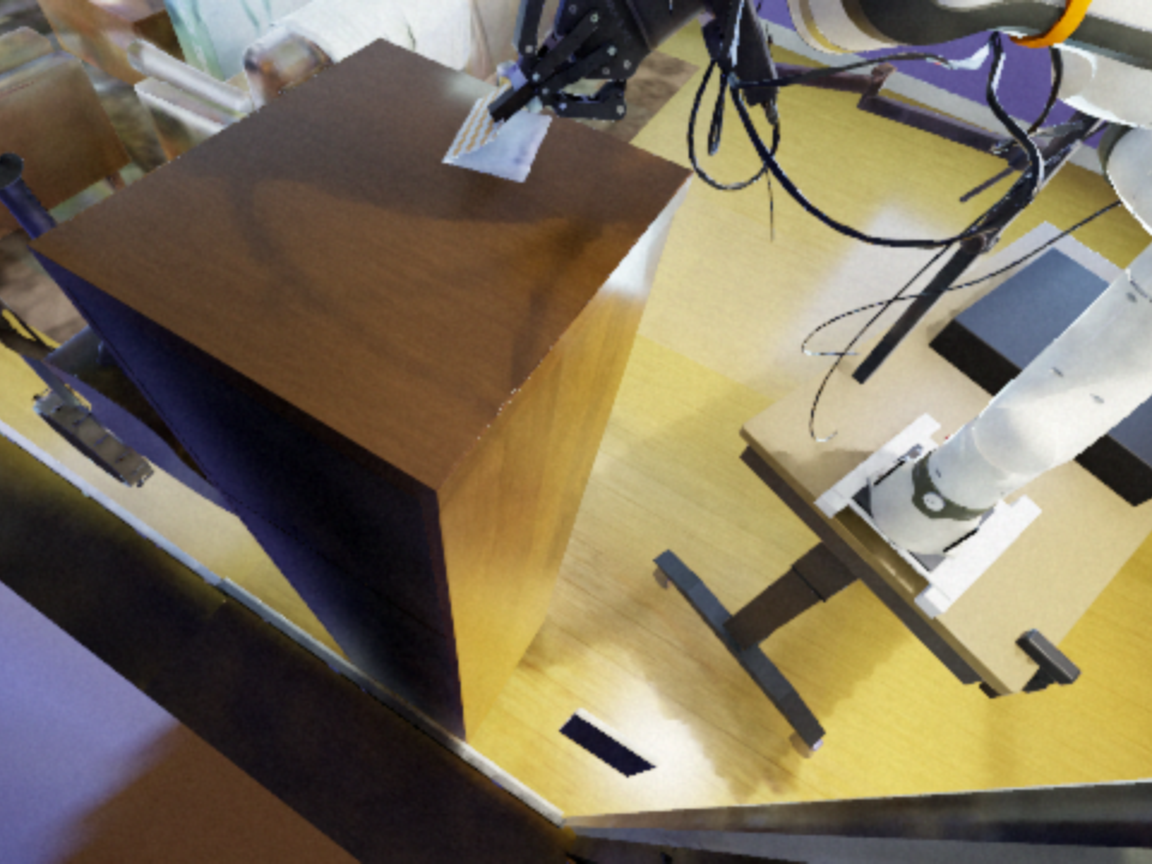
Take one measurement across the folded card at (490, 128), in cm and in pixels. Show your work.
Actual size ≈ 6.7 cm
Opposite edges: (466, 117), (535, 151)
Size in the image = √((535 − 466)² + (151 − 117)²) = 77 px
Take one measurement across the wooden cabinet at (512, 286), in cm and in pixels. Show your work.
Actual size ≈ 61.2 cm
Opposite edges: (230, 507), (673, 161)
Size in the image = √((673 − 230)² + (507 − 161)²) = 562 px
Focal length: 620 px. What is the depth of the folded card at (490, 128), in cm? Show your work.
Distance = focal length × actual size ÷ size in the image = 620 × 6.7 ÷ 77 = 53.9 cm
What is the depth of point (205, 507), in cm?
191.3
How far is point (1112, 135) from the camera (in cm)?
60.1
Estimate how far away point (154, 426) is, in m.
0.968
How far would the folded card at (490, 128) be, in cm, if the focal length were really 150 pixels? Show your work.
Distance = focal length × actual size ÷ size in the image = 150 × 6.7 ÷ 77 = 13.1 cm
